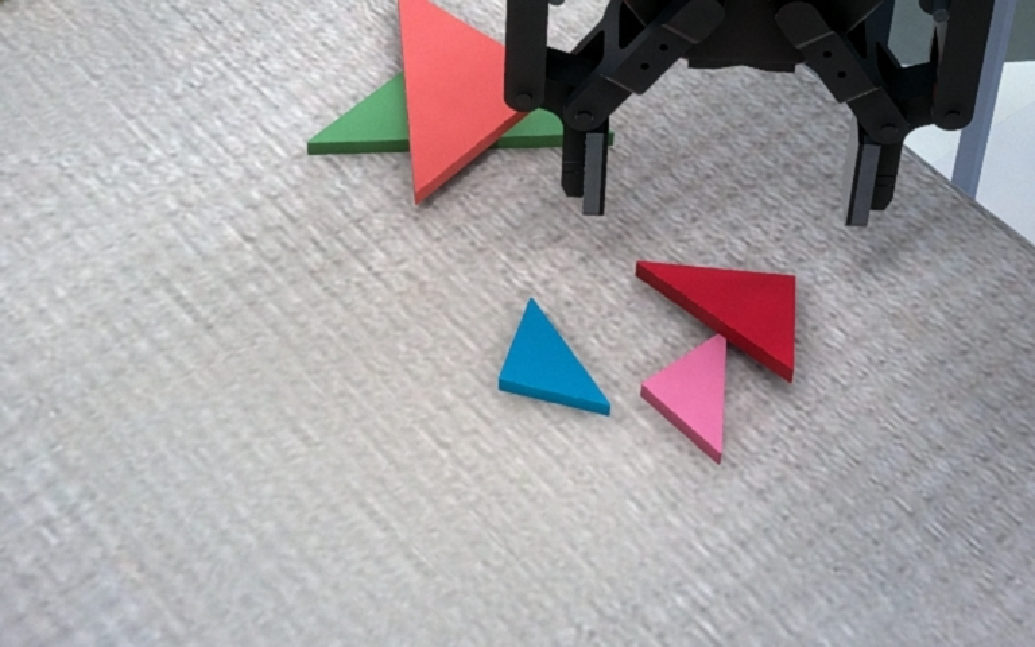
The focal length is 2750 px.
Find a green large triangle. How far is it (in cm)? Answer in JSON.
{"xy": [383, 112], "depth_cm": 91.2}
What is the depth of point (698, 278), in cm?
86.3
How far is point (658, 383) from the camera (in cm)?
83.6
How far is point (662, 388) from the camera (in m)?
0.834
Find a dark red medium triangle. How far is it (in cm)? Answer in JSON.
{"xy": [760, 321], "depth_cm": 84.6}
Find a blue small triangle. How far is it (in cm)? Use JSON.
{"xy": [531, 371], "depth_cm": 83.8}
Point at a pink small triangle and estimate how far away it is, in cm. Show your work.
Location: (697, 379)
Edges: (641, 396), (723, 399)
Size in the image = √((723 - 641)² + (399 - 396)²) = 82 px
True size ≈ 2.5 cm
Depth = focal length · true size / size in the image = 2750 · 2.5 / 82 = 83.8 cm
